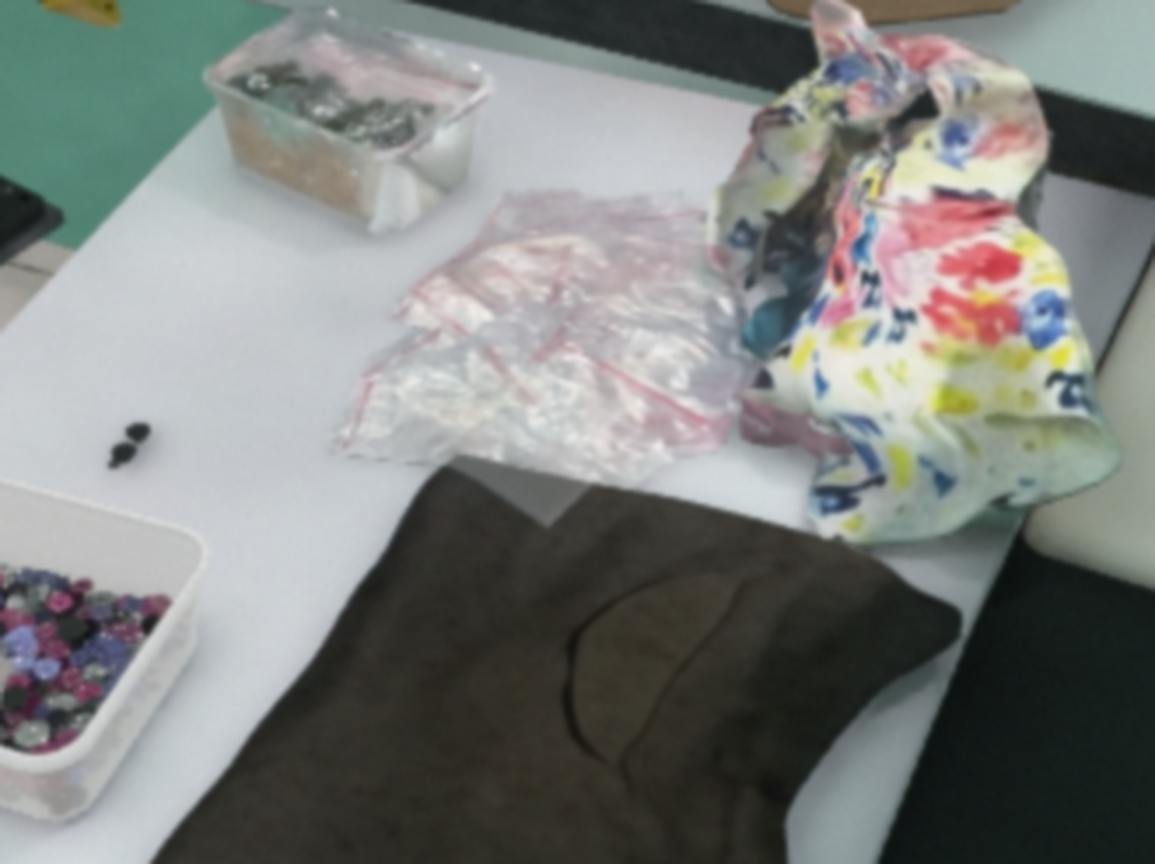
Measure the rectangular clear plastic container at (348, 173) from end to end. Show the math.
True span ≈ 20.5 cm
Opposite edges: (210, 63), (472, 168)
Span in pixels = √((472 − 210)² + (168 − 63)²) = 282 px
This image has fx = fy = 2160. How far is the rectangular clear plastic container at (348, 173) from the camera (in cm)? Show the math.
Distance from the camera = focal length × true span / span in pixels = 2160 × 20.5 / 282 = 157.0 cm
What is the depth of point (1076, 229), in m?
1.493
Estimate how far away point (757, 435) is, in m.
1.330
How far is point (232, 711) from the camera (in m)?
1.192
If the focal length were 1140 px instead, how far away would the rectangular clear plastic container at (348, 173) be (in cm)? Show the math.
Distance from the camera = focal length × true span / span in pixels = 1140 × 20.5 / 282 = 82.9 cm
